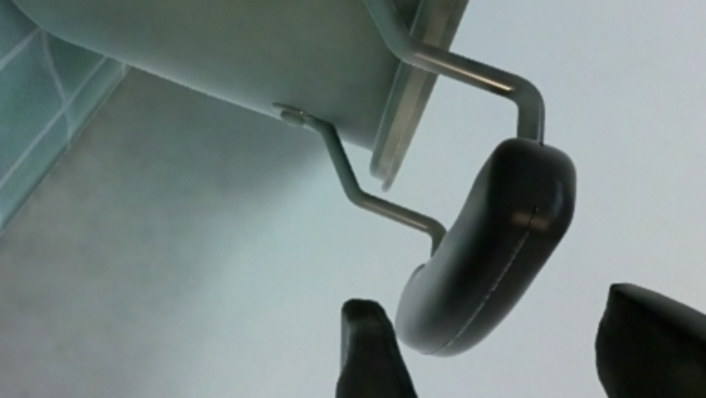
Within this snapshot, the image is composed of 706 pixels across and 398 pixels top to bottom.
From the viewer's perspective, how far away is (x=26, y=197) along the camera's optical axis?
23.8 cm

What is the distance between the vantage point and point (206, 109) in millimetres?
303

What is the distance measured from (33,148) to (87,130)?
0.056m

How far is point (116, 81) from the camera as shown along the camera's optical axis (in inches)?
11.12

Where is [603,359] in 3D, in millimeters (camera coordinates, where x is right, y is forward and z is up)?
(43, 126, -28)

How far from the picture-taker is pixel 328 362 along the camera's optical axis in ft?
0.790

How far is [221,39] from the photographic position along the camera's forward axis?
15.6cm

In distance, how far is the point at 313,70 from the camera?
156 millimetres

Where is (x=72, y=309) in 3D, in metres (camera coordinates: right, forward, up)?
(-0.104, 0.230, -0.041)

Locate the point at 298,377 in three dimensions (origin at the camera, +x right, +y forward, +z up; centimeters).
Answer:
(-2.1, 23.5, -6.3)

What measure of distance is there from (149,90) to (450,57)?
0.722 ft

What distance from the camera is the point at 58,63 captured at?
225mm

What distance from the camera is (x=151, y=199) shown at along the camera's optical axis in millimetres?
267

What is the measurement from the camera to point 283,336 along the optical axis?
9.57 inches
